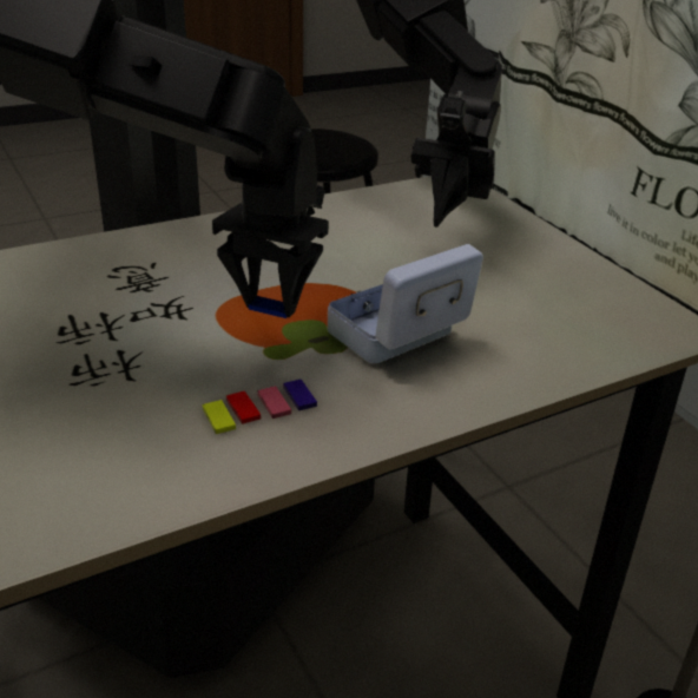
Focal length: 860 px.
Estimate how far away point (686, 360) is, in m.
1.029
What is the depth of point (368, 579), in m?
1.660
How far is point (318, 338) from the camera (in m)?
1.001
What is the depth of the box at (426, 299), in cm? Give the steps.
Real size ≈ 17.8 cm
Edge pixels: (334, 337), (478, 278)
Apparent size = sqrt((478 - 334)^2 + (337 - 278)^2) = 156 px
Depth = focal length * real size / apparent size = 860 * 17.8 / 156 = 98.1 cm
